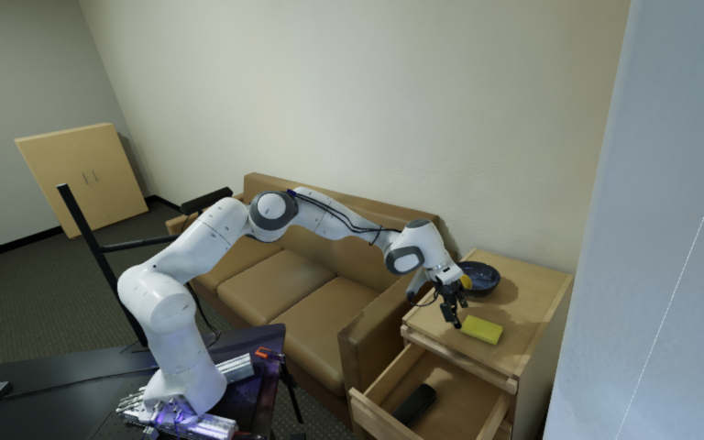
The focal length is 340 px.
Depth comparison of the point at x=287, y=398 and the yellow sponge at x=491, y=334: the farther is the point at x=287, y=398.
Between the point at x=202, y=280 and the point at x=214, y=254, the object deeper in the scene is the point at x=202, y=280.
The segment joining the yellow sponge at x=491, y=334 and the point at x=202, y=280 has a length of 1.83 meters.
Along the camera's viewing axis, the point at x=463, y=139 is 1.40 meters out.
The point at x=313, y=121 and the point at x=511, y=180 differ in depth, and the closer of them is the point at x=511, y=180.
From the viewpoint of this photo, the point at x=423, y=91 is 1.44 meters away.
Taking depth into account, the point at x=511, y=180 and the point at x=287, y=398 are 1.53 meters apart.
